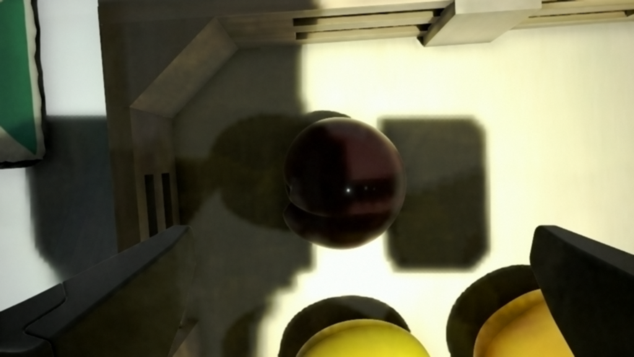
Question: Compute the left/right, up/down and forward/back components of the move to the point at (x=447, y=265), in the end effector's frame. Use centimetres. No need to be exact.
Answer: right by 5 cm / down by 6 cm / forward by 9 cm

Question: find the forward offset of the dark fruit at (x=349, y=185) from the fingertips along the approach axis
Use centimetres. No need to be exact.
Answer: 5 cm

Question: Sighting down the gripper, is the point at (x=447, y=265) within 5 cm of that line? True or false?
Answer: false

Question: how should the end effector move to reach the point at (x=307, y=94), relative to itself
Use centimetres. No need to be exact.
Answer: left by 2 cm / up by 1 cm / forward by 11 cm

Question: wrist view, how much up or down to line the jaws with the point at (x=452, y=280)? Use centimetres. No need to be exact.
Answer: down by 7 cm

